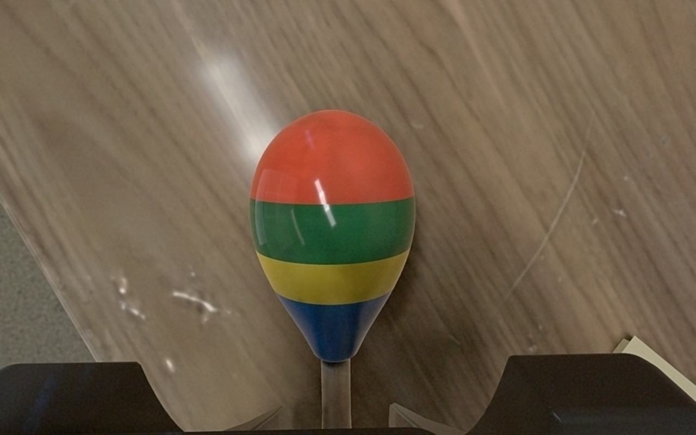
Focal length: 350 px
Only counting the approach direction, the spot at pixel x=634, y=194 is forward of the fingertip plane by 4 centimetres.
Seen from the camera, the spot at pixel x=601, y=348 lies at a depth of 16 centimetres.
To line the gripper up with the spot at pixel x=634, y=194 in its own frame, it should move 14 centimetres to the right and 8 centimetres up.
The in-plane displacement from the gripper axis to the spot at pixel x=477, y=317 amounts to 6 centimetres to the right and 3 centimetres up.
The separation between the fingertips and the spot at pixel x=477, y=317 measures 7 centimetres.
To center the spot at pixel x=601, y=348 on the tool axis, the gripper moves 12 centimetres to the right and 1 centimetre up.
